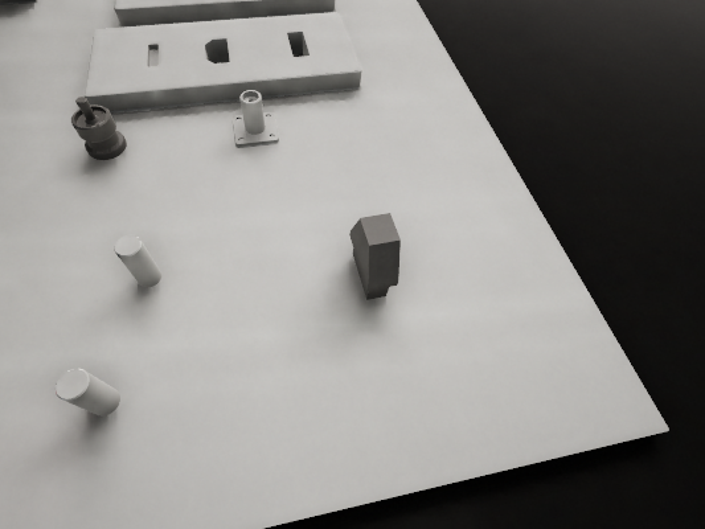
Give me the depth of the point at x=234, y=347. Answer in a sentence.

It's about 4.7 in away.

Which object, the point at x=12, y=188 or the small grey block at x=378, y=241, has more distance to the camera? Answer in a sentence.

That would be the point at x=12, y=188.

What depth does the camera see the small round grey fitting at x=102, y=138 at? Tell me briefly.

Roughly 5.7 in from the viewpoint.

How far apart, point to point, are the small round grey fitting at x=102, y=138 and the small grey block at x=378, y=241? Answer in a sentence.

They're about 4.4 in apart.

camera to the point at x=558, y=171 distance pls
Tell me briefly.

Maybe 7.1 in.

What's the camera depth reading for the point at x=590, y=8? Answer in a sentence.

It's 10.0 in away.

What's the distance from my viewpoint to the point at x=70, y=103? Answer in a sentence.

That's 6.6 in.

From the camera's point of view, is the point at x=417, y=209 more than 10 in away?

Nope

